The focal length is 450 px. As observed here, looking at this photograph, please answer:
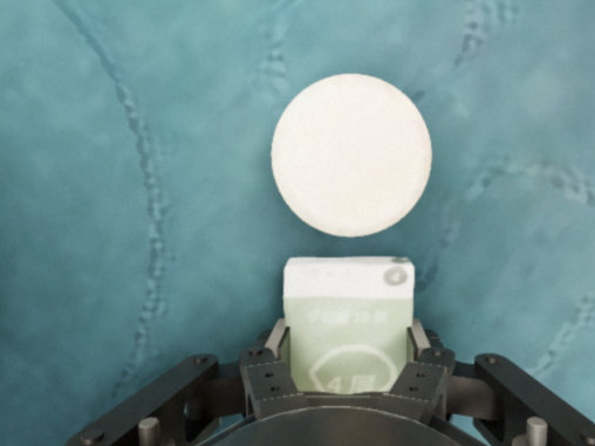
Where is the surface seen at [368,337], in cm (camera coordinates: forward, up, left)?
(19.2, -4.9, -3.1)

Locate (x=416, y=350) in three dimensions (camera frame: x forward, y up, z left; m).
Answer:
(0.167, -0.048, -0.045)

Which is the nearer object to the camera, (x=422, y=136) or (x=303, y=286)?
(x=422, y=136)

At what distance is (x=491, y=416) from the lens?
0.481 ft

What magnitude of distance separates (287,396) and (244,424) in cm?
1.5

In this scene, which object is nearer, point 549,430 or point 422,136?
point 549,430

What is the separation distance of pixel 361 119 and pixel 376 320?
3.40 inches

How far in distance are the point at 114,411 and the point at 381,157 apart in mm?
110

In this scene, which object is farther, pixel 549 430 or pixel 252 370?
pixel 252 370

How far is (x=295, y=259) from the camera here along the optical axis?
0.674 feet

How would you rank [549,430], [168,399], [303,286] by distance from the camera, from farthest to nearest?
[303,286], [168,399], [549,430]

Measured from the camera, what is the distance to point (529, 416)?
0.390 feet

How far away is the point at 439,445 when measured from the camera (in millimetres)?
72

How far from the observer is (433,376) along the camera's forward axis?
130 millimetres

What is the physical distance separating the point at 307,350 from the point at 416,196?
8.6 cm

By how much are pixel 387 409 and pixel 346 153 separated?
83 millimetres

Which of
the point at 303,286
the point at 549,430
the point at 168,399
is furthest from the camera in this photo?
the point at 303,286

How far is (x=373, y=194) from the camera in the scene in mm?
155

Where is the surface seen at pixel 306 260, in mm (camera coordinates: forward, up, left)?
(202, -17, -5)

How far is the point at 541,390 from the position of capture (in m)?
0.128

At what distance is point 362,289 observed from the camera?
0.190m

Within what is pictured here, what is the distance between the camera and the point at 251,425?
8.0cm
